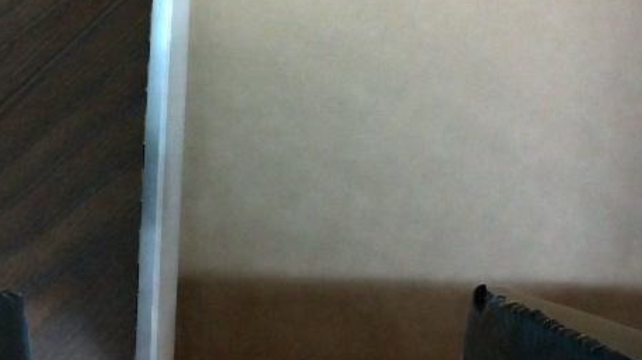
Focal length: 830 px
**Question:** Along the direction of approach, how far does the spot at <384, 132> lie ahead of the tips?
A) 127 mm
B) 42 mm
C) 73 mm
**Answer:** A) 127 mm

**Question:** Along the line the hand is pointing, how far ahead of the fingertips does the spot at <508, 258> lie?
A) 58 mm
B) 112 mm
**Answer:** B) 112 mm

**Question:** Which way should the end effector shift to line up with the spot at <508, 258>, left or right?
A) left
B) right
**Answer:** B) right

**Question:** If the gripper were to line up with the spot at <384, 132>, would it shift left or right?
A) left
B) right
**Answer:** B) right

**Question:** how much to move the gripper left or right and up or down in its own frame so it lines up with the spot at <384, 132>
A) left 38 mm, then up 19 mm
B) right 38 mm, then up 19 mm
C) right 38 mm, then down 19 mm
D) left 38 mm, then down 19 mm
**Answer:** C) right 38 mm, then down 19 mm

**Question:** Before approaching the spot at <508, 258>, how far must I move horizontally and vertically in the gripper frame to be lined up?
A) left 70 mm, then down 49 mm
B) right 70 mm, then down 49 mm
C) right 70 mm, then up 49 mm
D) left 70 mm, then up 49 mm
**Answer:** B) right 70 mm, then down 49 mm

